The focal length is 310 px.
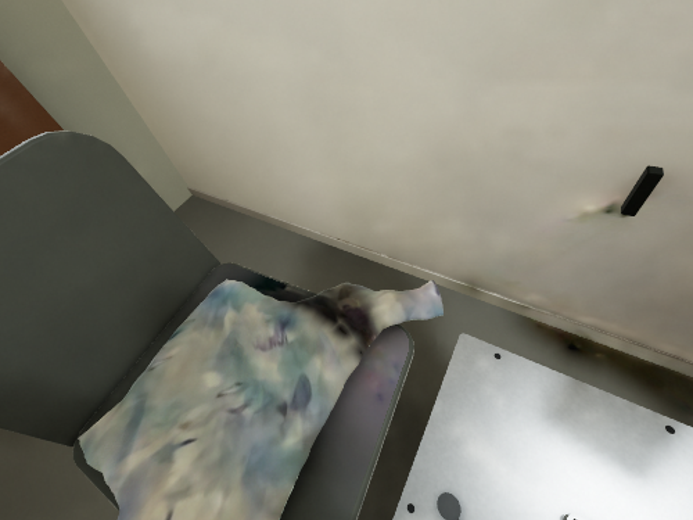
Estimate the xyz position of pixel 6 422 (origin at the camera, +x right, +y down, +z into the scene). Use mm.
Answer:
(-539, 256, 471)

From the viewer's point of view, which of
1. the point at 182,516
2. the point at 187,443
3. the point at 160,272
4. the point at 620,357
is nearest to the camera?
the point at 182,516

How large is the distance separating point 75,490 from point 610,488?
3.973ft

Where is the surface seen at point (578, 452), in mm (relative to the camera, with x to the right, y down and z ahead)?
(294, 245, 438)

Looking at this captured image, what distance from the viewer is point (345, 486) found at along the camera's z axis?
472 millimetres

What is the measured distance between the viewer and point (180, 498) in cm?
42.0

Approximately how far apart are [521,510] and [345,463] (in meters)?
0.226

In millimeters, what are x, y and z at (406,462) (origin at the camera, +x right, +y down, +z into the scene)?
(141, 492, 807)

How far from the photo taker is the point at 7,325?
449mm

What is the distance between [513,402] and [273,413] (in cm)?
35.3

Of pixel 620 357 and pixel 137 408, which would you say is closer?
pixel 137 408

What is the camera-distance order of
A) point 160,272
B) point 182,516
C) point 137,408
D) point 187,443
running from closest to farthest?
point 182,516 < point 187,443 < point 137,408 < point 160,272

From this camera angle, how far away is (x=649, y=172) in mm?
524

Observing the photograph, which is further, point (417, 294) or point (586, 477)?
point (417, 294)

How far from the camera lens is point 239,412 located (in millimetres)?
497

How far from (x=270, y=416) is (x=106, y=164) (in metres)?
0.516

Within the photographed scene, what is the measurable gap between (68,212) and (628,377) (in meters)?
1.282

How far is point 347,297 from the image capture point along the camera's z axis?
1.942ft

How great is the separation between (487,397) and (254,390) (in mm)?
358

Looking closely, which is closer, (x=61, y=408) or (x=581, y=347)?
(x=61, y=408)

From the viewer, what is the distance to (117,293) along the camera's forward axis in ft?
1.886

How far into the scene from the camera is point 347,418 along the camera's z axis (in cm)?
52.3

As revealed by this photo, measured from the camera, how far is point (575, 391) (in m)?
0.478
